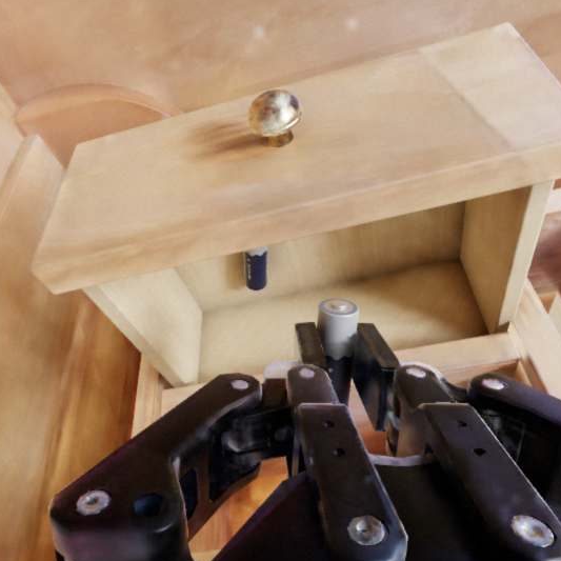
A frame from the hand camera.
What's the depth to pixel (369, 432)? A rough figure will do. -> 30 cm
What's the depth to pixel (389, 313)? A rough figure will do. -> 29 cm
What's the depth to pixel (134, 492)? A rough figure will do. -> 8 cm
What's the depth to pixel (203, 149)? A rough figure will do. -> 20 cm
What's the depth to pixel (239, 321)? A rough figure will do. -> 31 cm
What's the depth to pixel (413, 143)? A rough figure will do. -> 17 cm
